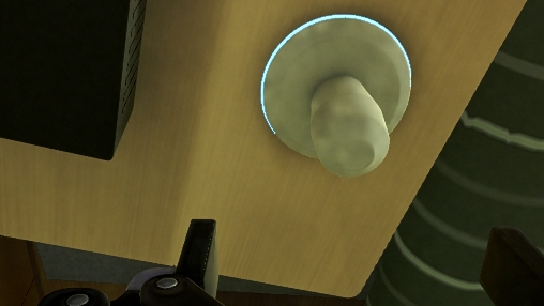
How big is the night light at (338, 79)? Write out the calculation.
Real size ≈ 12.2 cm
Endpoints: (306, 156), (365, 18)
Size in pixels = √((365 − 306)² + (156 − 18)²) = 150 px
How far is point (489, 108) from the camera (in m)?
1.115
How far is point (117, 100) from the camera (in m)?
0.342
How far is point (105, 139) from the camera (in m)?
0.359
